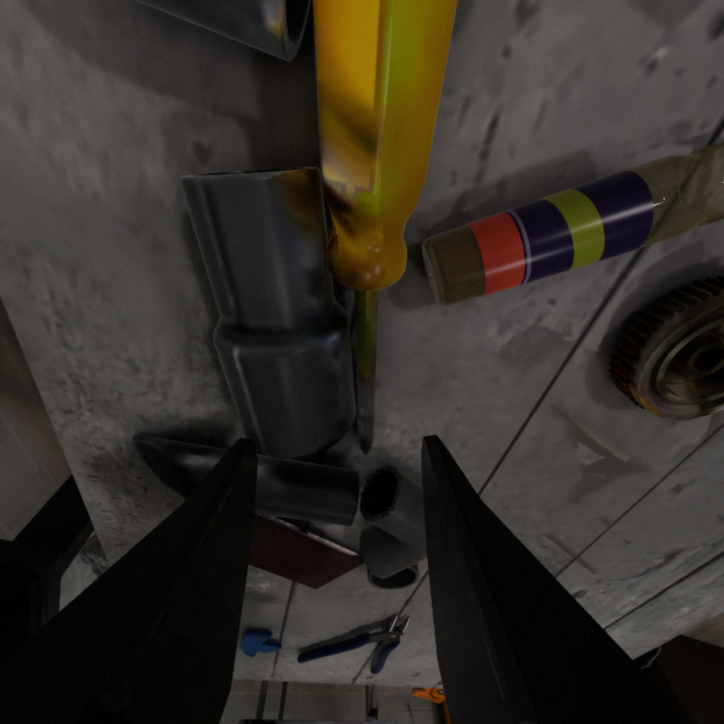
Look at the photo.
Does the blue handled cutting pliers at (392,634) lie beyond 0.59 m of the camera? no
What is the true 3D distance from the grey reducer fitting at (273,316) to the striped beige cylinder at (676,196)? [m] about 0.109 m
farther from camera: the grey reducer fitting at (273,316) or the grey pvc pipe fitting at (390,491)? the grey pvc pipe fitting
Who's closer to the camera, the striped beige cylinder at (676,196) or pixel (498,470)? the striped beige cylinder at (676,196)
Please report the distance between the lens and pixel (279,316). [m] about 0.084 m
